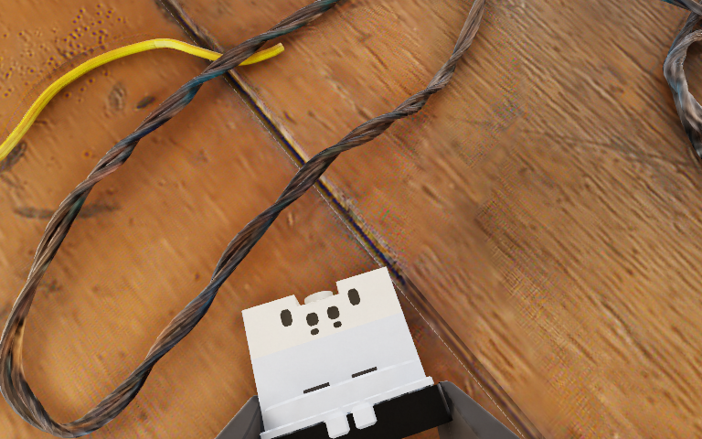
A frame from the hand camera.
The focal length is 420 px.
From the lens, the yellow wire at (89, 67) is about 14.3cm away.
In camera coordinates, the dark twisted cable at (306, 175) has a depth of 11.0cm.
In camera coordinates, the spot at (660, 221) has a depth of 13.1cm.
